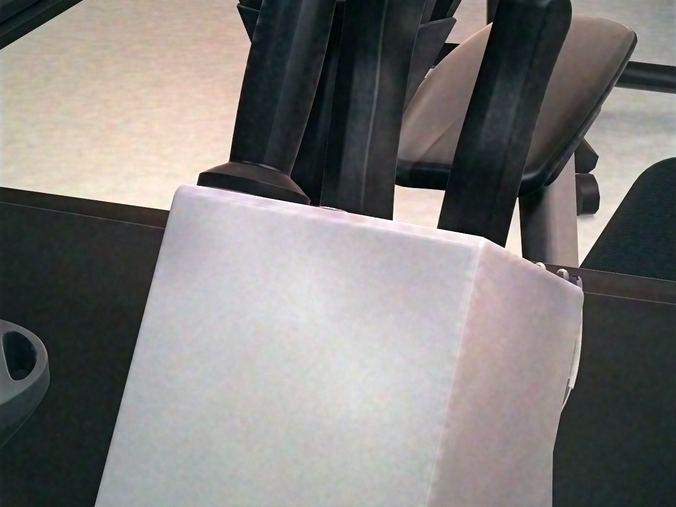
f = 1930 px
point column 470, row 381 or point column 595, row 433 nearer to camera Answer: Point column 470, row 381
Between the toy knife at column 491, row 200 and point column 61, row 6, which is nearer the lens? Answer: The toy knife at column 491, row 200
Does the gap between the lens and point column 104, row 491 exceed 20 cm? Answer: Yes
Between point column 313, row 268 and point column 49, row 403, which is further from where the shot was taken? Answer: Point column 49, row 403
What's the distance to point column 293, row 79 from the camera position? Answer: 39.4 cm
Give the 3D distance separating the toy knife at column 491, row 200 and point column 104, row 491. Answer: 9.6 cm
